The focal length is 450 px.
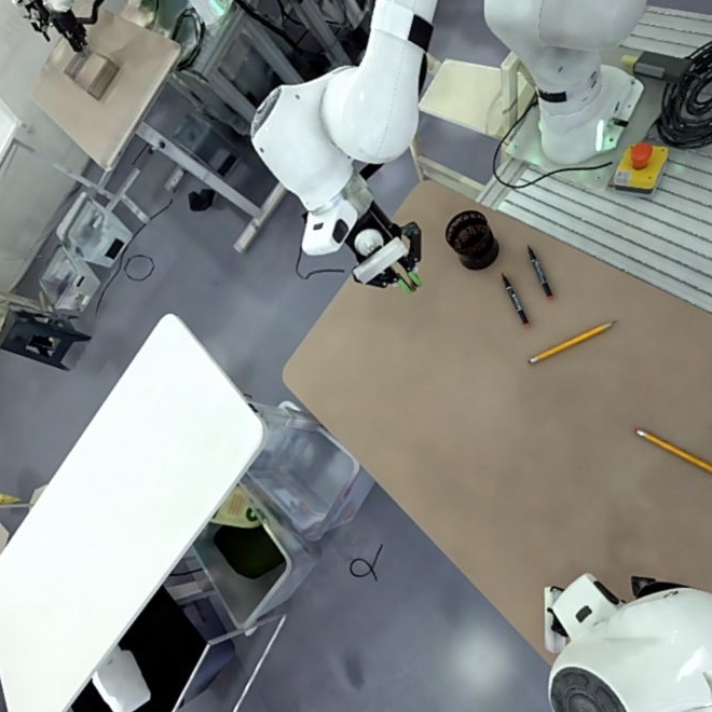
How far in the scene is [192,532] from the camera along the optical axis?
1134 mm

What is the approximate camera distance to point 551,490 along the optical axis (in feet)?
2.500

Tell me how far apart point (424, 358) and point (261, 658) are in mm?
1726

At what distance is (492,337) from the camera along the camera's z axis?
2.877 ft

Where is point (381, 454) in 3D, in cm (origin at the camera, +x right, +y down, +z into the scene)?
(5.4, 20.7, 93.3)

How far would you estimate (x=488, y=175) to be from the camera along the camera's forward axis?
1.970 m

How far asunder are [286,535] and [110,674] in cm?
72.6

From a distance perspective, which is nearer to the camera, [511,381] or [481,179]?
[511,381]

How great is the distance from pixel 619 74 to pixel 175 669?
2.132 meters

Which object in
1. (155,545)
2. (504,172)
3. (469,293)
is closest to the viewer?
(469,293)

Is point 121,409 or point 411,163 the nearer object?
point 121,409

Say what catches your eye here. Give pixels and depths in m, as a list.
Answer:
- emergency stop button (643, 160): 0.850 m
- black mesh pen holder (489, 252): 0.881 m

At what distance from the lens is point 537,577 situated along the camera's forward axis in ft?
2.431

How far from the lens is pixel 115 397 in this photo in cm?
142.9

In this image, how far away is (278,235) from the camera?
252.8 centimetres

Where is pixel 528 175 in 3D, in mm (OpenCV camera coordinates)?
(412, -431, 1062)

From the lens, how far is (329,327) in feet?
3.541

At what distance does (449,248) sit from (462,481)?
489 mm
